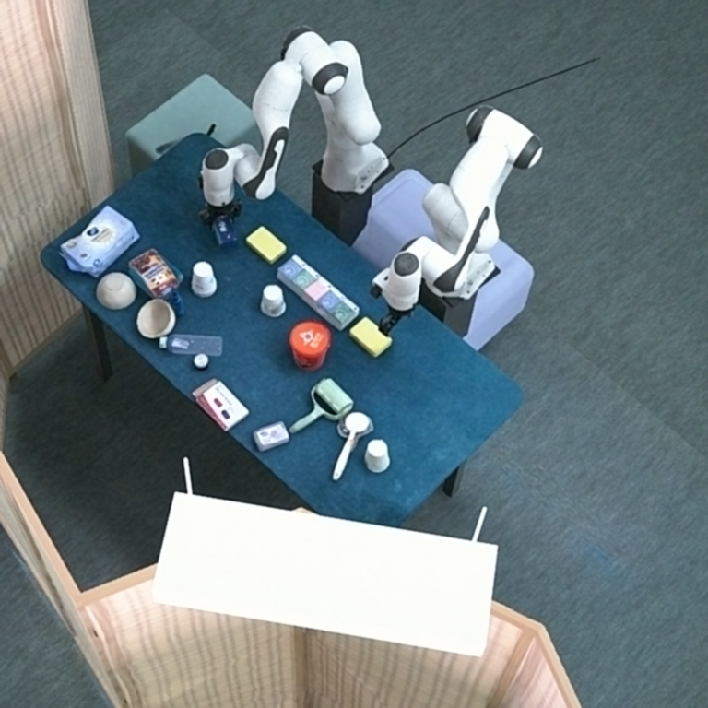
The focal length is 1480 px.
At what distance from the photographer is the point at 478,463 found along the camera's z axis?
511.2 cm

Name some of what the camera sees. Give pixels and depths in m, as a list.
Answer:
- tissue multipack (333, 312): 4.446 m
- yellow sponge (268, 247): 4.566 m
- green lint roller (327, 387): 4.318 m
- light blue wipes pack (98, 256): 4.466 m
- white paper cup (374, 448): 4.198 m

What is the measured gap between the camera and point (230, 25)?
598.8 cm

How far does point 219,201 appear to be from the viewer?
436.7cm

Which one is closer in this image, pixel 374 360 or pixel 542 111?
pixel 374 360

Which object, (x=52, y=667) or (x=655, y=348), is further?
(x=655, y=348)

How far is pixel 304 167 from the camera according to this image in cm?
567.1

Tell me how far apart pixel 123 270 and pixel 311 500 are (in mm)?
949

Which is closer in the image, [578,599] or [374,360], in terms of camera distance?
[374,360]

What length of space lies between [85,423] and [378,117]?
1.700 m

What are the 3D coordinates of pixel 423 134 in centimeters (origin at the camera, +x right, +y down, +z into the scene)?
(27.2, -85.8, 577.4)

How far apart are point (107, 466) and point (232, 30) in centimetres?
196.0

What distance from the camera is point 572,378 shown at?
17.349ft

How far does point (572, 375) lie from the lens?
5.293 metres

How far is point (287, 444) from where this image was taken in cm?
428.0

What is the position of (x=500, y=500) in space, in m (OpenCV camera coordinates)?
(0.499, 0.499, 5.049)

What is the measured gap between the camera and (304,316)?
4.487m

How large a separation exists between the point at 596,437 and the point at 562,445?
12.7 cm
